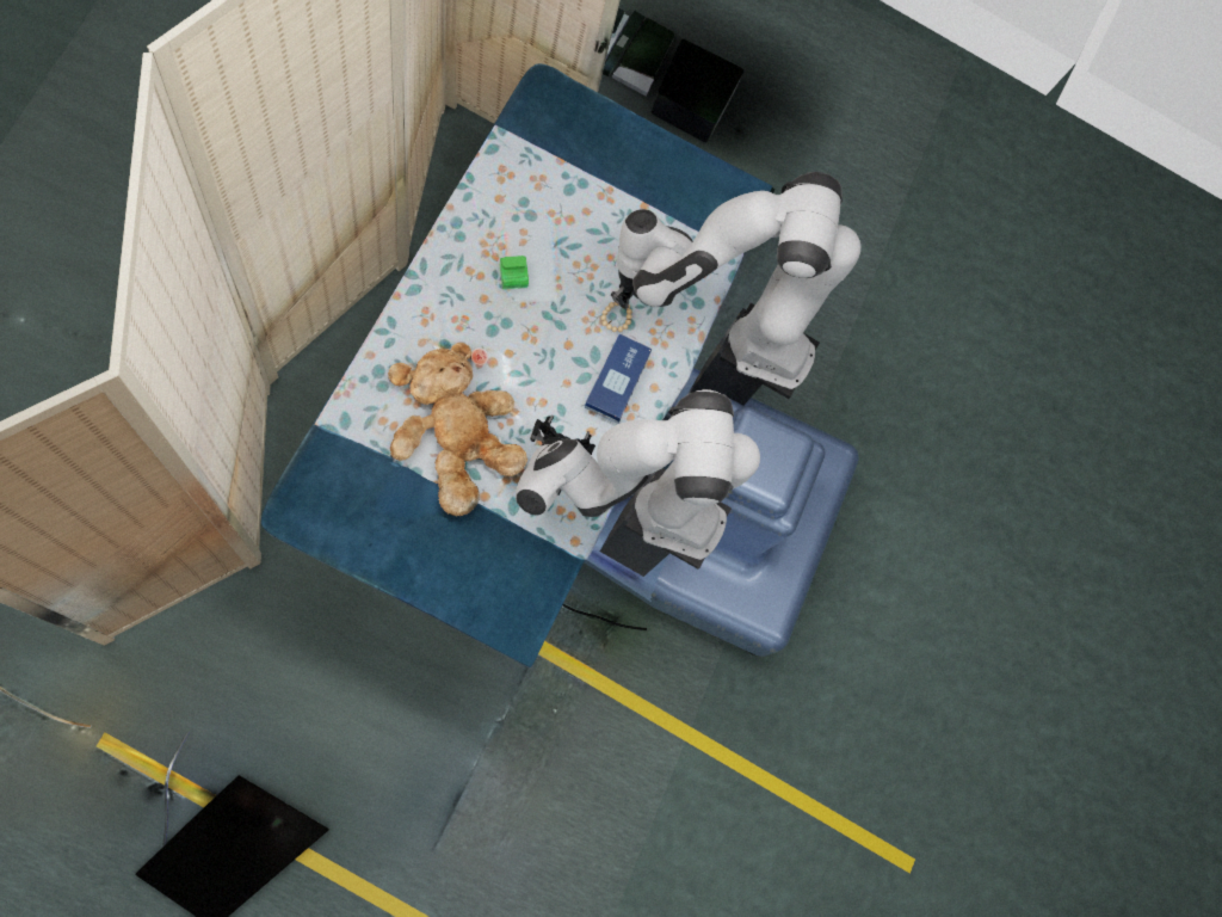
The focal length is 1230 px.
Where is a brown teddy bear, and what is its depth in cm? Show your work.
Pixel: (443, 386)
Opposite edges: (426, 353), (478, 500)
Span in pixels = √((478 - 426)² + (500 - 353)²) = 156 px
Physical span ≈ 37.1 cm
Depth = focal length · physical span / span in pixels = 1230 · 37.1 / 156 = 292.5 cm
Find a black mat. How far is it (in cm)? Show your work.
Pixel: (227, 832)
Opposite edges: (196, 814), (263, 885)
Span in pixels = √((263 - 196)² + (885 - 814)²) = 98 px
Physical span ≈ 26.3 cm
Depth = focal length · physical span / span in pixels = 1230 · 26.3 / 98 = 330.1 cm
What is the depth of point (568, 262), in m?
3.092
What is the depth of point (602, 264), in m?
3.104
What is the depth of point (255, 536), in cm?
342.4
